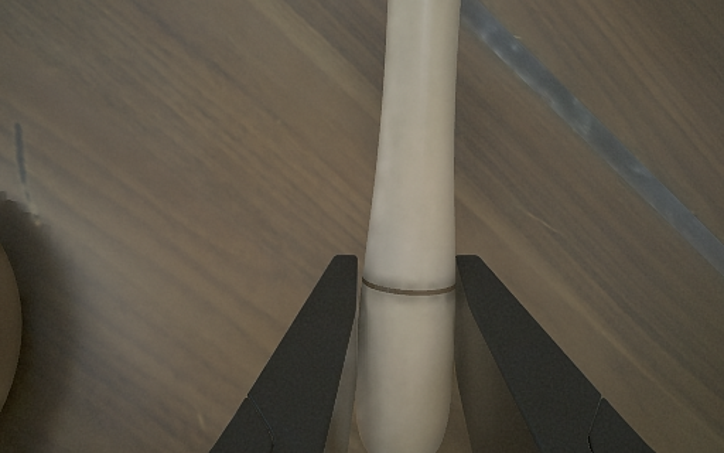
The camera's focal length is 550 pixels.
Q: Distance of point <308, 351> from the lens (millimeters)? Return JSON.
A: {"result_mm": 73}
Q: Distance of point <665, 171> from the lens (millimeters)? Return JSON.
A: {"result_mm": 318}
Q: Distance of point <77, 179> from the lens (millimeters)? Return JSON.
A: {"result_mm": 200}
